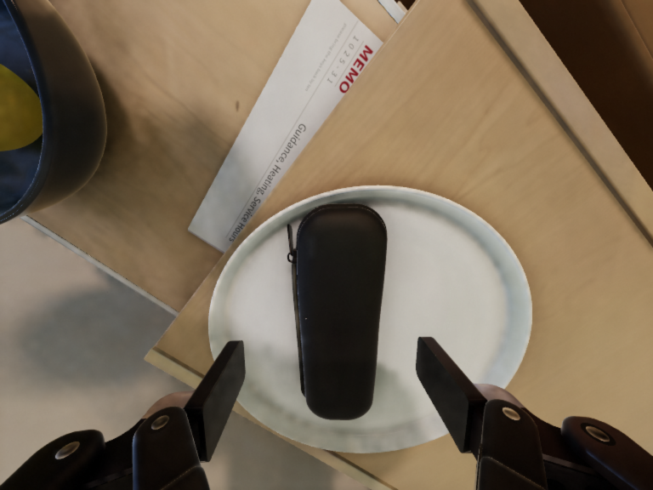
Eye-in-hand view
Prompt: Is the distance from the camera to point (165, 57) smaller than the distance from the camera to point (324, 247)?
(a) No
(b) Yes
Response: (a) No

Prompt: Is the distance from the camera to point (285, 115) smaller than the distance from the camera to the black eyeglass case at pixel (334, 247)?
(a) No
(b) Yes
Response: (a) No

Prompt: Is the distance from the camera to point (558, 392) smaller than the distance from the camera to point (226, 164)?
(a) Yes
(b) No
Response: (b) No

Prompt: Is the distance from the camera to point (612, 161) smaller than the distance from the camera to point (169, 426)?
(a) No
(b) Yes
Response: (a) No

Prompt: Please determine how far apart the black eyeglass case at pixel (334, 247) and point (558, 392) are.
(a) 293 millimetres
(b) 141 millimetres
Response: (a) 293 millimetres

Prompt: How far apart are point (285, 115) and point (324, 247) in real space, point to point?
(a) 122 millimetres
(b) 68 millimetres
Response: (a) 122 millimetres

